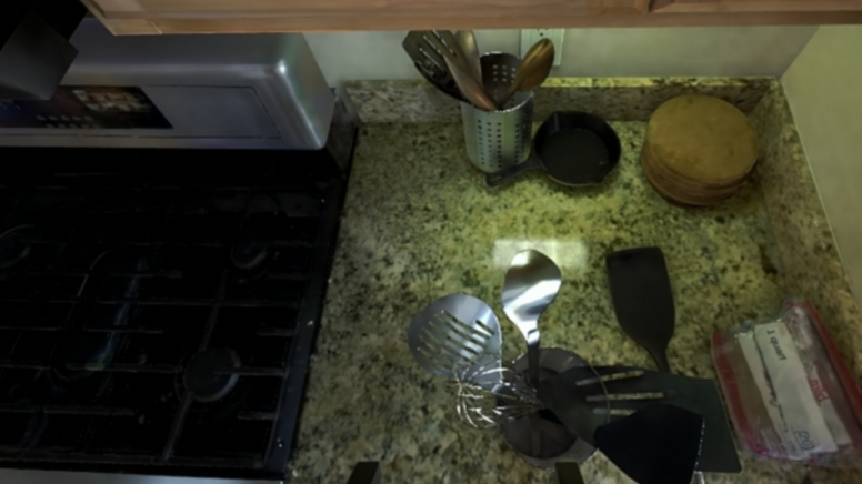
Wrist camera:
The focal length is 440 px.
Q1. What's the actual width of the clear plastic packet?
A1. 159 mm.

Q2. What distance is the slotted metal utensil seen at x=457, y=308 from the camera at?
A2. 457 mm.

